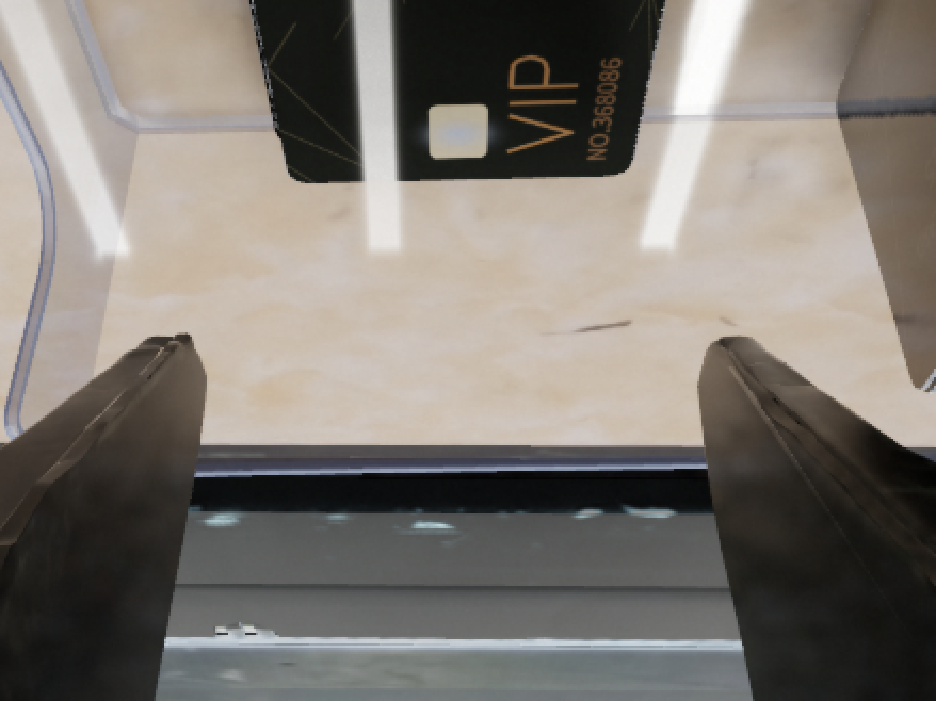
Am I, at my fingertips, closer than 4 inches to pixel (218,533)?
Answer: No.
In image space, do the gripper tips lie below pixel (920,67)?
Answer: Yes.
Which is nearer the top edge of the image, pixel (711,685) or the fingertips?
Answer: The fingertips.
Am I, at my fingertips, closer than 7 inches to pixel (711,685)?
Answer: No.
